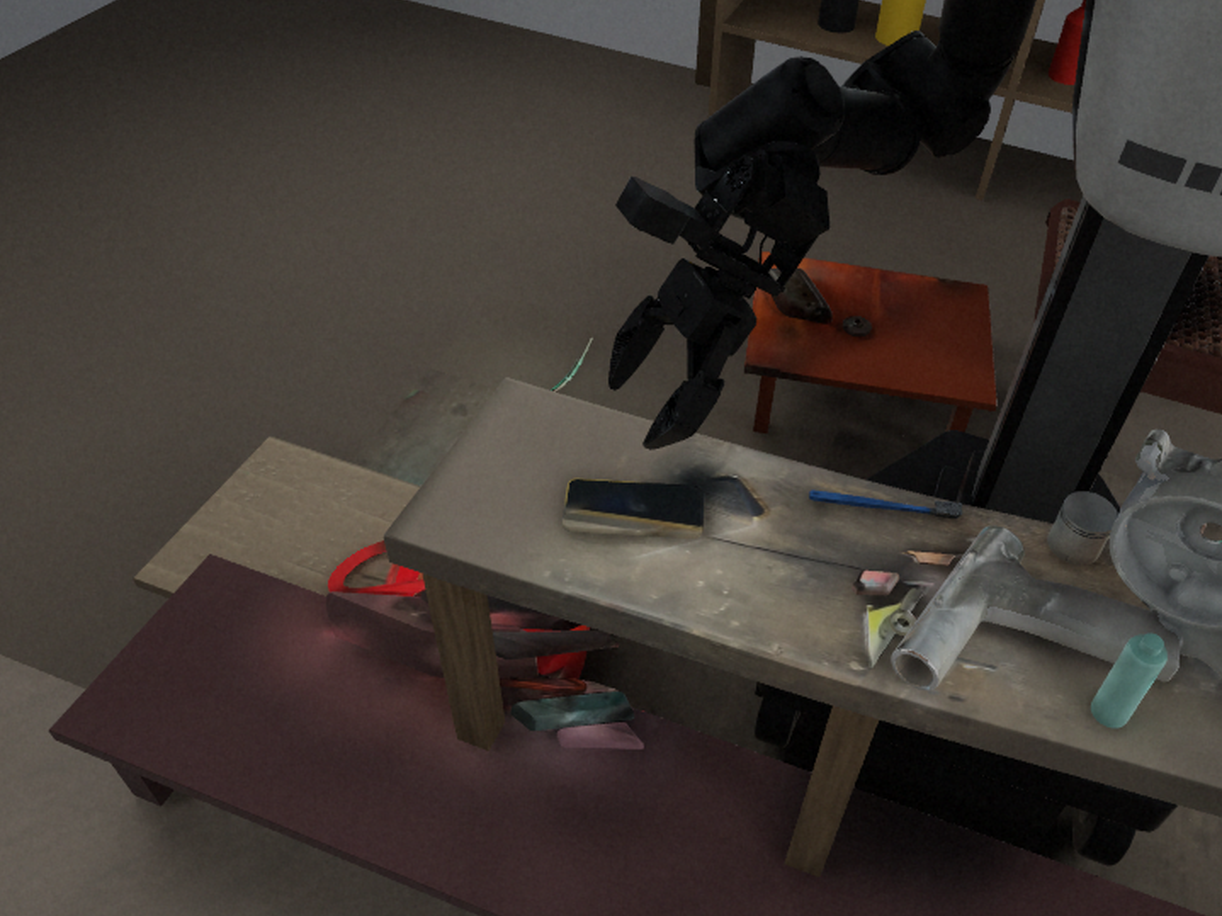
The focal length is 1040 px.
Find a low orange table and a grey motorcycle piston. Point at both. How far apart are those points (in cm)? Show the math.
Low orange table: pixel (930, 350), depth: about 211.1 cm
Grey motorcycle piston: pixel (1076, 520), depth: about 109.6 cm
Gap across the image: about 30.9 cm
Depth gap = 211.1 - 109.6 = 101.5 cm
Total distance = sqrt(gap across the image^2 + depth gap^2) = sqrt(30.9^2 + 101.5^2) = 106.1 cm
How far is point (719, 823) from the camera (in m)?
1.39
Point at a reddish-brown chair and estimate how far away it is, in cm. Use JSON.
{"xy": [1205, 376], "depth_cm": 186.3}
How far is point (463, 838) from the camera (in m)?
1.35
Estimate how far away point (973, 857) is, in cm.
138.6
